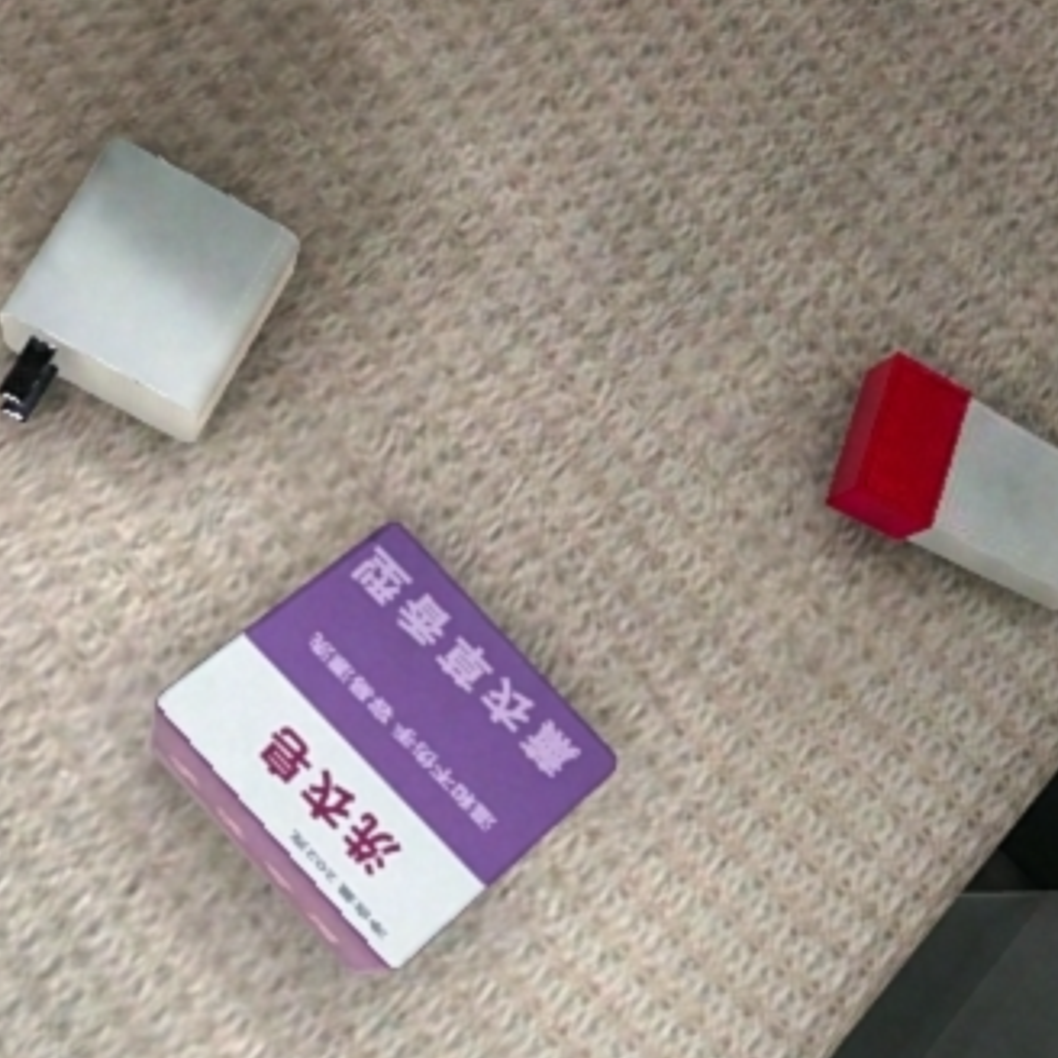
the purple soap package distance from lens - 12.6 inches
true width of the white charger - 2.0 inches
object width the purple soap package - 2.9 inches
